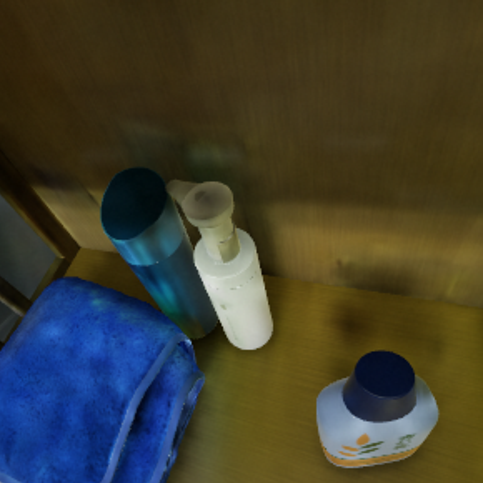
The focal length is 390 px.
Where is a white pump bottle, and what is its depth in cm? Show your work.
Pixel: (243, 328)
Edge pixels: (210, 297), (263, 284)
Span in pixels = √((263 − 210)² + (297 − 284)²) = 55 px
Real span ≈ 4.2 cm
Distance from the camera = focal length × real span / span in pixels = 390 × 4.2 / 55 = 29.8 cm
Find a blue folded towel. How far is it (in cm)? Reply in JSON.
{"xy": [79, 460], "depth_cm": 28.8}
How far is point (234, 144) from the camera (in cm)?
27.7
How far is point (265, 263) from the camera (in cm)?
38.8
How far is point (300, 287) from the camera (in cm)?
38.6
